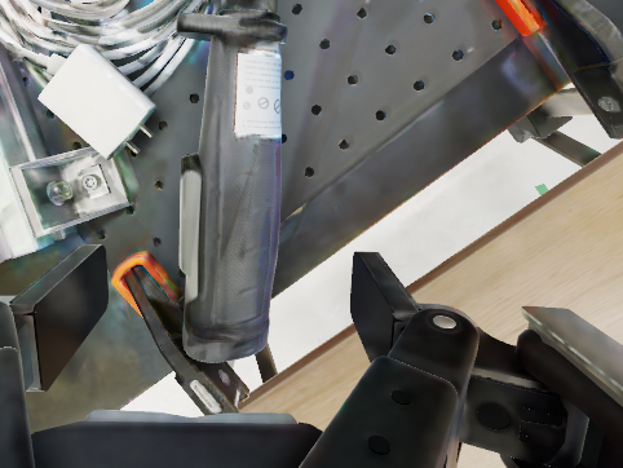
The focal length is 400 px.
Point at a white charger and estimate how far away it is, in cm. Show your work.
Pixel: (107, 129)
Endpoints: (77, 133), (126, 77)
Apparent size = sqrt((126 - 77)^2 + (133 - 77)^2) = 74 px
Physical size ≈ 3.9 cm
Depth = focal length * physical size / apparent size = 400 * 3.9 / 74 = 21.1 cm
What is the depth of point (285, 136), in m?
0.233
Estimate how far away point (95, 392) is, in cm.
27.4
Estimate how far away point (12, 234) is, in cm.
20.7
